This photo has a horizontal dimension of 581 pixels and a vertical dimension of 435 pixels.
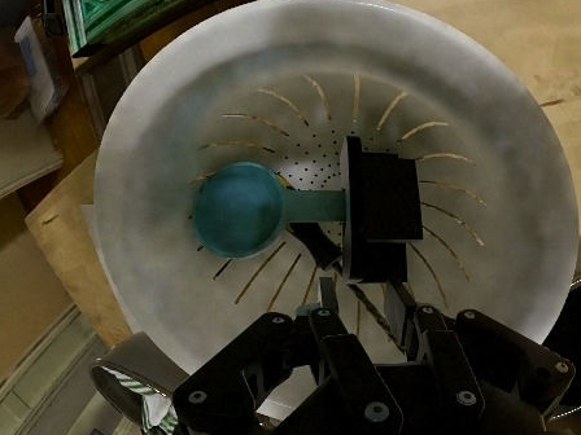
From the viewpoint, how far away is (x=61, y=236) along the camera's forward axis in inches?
17.27

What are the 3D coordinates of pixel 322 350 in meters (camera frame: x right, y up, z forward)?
(0.010, -0.044, 0.095)

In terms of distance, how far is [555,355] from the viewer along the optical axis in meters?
0.073

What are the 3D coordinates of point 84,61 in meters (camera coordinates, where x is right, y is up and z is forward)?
(-0.326, 0.255, 0.368)

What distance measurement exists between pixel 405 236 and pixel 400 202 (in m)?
0.021

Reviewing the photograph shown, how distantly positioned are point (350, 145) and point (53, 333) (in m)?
1.898

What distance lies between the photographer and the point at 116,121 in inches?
4.83

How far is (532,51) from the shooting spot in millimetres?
173

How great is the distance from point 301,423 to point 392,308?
9.5cm

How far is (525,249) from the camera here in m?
0.114

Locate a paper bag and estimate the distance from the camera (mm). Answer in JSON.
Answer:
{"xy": [8, 87], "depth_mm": 1066}

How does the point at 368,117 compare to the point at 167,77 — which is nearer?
the point at 167,77

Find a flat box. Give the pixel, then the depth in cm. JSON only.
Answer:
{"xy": [44, 92], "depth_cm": 127.0}

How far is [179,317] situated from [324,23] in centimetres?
20.1

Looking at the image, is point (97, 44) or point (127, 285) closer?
point (127, 285)

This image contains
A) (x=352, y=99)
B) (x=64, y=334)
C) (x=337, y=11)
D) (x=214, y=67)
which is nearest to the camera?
(x=337, y=11)

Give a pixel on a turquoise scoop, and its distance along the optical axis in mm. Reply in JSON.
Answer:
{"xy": [371, 237], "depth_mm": 174}

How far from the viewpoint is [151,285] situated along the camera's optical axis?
0.189 metres

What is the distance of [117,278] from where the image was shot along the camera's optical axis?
175 millimetres

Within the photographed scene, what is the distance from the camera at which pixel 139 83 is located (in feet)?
0.366
